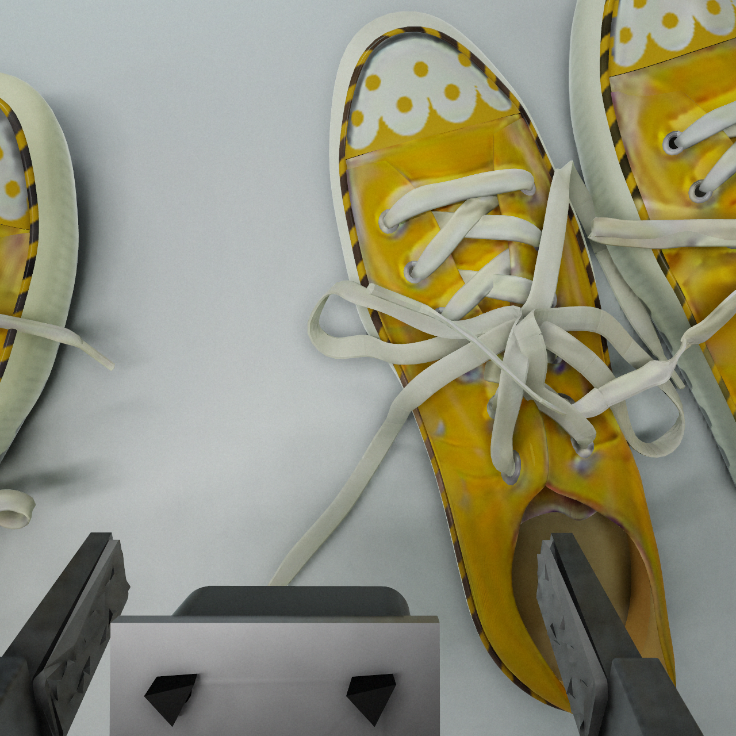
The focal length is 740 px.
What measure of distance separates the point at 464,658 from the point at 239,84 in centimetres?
24.3

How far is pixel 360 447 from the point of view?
28.7cm

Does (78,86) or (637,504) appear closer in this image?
(637,504)

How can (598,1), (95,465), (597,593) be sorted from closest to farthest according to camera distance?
(597,593)
(598,1)
(95,465)

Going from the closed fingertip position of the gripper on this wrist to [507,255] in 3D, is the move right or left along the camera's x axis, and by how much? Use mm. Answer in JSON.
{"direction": "right", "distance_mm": 53}

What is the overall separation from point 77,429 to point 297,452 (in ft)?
0.282

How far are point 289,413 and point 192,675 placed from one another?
228 millimetres

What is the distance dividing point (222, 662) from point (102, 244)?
10.30 inches

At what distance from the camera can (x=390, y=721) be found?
0.061 metres

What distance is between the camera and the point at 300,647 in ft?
0.199

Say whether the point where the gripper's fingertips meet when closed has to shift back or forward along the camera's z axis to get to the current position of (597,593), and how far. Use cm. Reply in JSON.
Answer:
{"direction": "back", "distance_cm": 2.0}

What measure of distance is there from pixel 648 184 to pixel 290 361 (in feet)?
0.477

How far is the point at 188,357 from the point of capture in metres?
0.290

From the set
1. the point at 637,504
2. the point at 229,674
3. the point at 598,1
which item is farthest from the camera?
the point at 598,1

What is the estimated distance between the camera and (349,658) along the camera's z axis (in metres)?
0.061

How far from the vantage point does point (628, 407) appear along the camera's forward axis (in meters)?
0.289

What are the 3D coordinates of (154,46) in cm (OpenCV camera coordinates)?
(-8.7, -13.1, 30.2)

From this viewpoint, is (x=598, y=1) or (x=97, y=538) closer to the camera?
(x=97, y=538)

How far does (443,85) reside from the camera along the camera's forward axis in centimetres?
24.9

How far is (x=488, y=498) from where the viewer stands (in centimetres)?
23.1

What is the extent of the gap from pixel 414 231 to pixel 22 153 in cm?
13.5

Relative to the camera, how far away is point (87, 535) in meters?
0.283

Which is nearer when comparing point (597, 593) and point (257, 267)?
point (597, 593)

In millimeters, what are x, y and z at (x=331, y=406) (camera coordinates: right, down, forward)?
(-14, 15, 288)

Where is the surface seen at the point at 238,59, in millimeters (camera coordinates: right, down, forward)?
(-53, -126, 301)

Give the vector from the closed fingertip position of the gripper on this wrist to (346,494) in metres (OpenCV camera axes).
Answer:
(-0.001, 0.007, 0.127)

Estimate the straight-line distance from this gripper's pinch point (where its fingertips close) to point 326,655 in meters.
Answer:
0.096
